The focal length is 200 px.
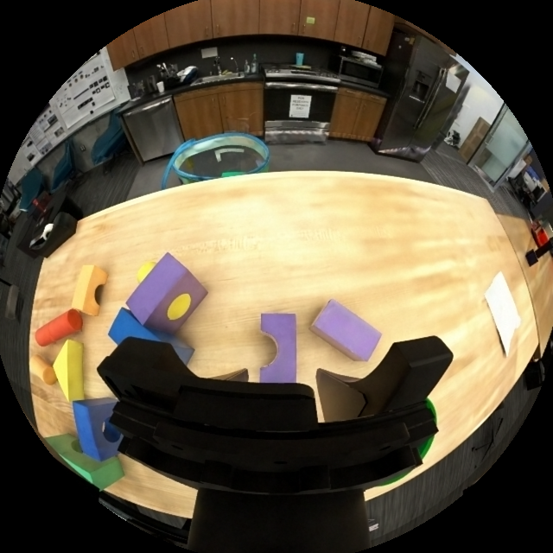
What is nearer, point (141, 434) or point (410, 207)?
point (141, 434)

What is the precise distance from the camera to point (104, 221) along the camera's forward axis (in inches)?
11.95

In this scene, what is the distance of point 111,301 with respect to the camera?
240 millimetres

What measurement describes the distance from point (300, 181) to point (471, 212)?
542 mm

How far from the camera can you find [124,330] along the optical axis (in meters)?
0.156

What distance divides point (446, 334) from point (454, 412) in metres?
0.146

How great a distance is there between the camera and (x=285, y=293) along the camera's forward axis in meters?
0.257

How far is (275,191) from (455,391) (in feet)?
1.579

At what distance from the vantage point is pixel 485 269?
0.951 feet

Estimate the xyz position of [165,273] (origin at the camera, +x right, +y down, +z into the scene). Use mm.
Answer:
(-113, -3, 180)

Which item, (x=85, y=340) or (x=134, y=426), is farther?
(x=85, y=340)

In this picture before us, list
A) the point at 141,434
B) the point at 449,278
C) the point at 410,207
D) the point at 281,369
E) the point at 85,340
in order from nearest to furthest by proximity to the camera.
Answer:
the point at 141,434 < the point at 281,369 < the point at 85,340 < the point at 449,278 < the point at 410,207

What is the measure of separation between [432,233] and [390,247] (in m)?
0.136

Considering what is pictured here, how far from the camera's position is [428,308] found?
252 mm

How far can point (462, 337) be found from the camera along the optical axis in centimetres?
23.1

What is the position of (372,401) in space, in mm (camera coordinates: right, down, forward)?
(34, 44, 55)

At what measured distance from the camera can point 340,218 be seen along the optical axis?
1.017 ft
